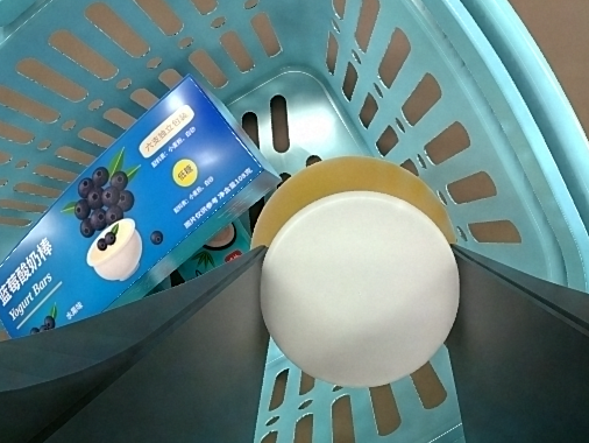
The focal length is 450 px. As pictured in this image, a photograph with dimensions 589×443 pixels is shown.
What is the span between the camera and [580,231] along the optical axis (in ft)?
0.349

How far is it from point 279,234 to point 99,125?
195mm

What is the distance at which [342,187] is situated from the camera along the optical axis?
4.52 inches

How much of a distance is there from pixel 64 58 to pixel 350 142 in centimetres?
18.0

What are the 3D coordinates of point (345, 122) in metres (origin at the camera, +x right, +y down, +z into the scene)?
(0.032, -0.063, 0.287)

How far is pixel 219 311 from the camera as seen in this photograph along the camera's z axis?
2.38 inches

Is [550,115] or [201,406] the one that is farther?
[550,115]

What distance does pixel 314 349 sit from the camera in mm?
84

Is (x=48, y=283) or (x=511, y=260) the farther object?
(x=48, y=283)

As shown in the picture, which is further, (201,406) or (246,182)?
(246,182)

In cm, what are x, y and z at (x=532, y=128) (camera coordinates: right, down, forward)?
(6.3, -2.5, 10.8)

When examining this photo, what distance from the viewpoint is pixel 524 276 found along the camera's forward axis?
61 millimetres

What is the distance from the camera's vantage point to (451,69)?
127mm

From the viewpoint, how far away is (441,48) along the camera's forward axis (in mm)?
126

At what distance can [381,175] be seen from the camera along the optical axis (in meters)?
0.122

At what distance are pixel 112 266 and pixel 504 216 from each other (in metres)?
0.175

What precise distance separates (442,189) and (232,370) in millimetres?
151

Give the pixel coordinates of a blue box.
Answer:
(135,233)
